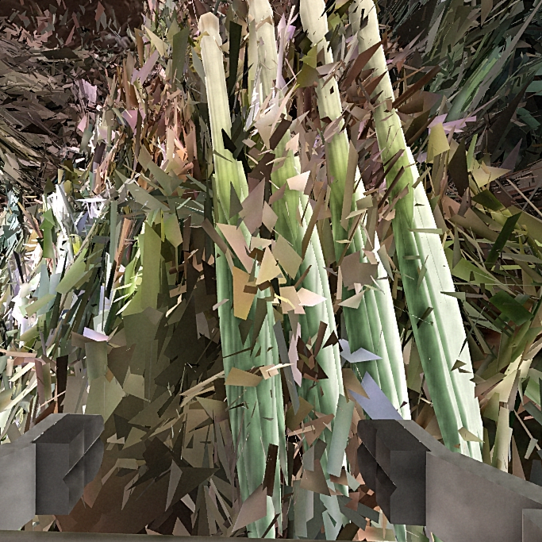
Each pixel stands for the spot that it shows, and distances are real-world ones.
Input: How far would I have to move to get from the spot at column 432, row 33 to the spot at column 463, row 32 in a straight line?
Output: 3.1 cm
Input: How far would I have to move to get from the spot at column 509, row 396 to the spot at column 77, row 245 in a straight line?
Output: 48.9 cm
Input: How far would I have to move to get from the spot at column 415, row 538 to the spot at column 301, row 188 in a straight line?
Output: 33.6 cm
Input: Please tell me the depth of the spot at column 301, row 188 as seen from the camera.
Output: 24.6 cm
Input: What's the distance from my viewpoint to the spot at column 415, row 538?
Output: 26.9 cm
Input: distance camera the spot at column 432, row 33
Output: 32.8 cm
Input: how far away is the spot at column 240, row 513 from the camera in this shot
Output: 15.9 cm
